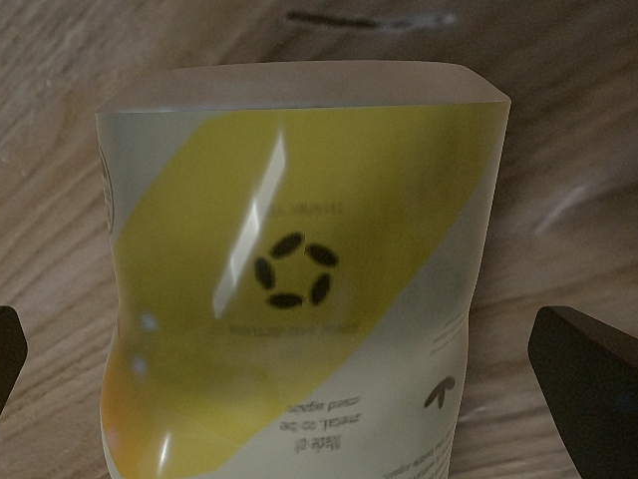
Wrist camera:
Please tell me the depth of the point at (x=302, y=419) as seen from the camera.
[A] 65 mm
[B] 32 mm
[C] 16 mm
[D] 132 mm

A

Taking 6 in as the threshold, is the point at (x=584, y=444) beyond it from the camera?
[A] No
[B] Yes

A

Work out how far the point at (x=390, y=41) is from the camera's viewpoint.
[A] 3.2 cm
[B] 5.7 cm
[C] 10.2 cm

C

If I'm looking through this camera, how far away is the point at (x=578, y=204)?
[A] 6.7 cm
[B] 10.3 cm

B

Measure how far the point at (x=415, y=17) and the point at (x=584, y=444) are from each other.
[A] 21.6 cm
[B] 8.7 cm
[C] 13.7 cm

B

